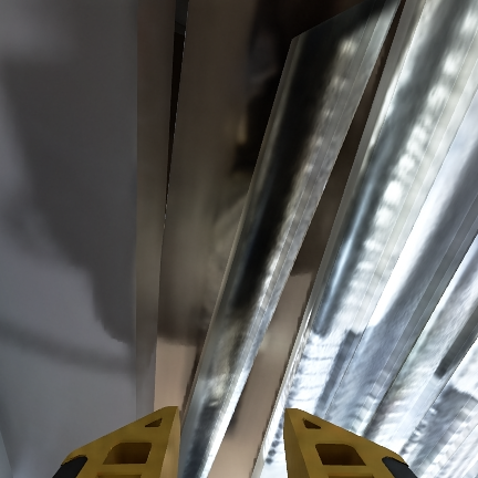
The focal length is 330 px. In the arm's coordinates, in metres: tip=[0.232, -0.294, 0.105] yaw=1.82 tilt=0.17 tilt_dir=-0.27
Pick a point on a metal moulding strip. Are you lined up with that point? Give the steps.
Metal moulding strip: at (318, 117)
Where the gripper would land: (237, 332)
Offset right in the picture ~ 0.025 m
Offset up in the picture ~ 0.095 m
Picture right, in the arm's axes = (cos(yaw), sin(yaw)) = (cos(1.82), sin(1.82)) = (-0.247, 0.969)
Picture up, in the arm's axes = (-sin(yaw), cos(yaw)) = (-0.969, -0.247)
Move = offset right * picture right + offset up * picture up = 0.025 * (-0.247, 0.969) + 0.095 * (-0.969, -0.247) = (-0.098, 0.001) m
Target = tip + move = (0.232, -0.294) + (-0.098, 0.001) = (0.134, -0.293) m
Distance to move = sqrt((-0.098)**2 + 0.001**2) = 0.098 m
Lined up (within 0.02 m)? 0.098 >= 0.02, so no
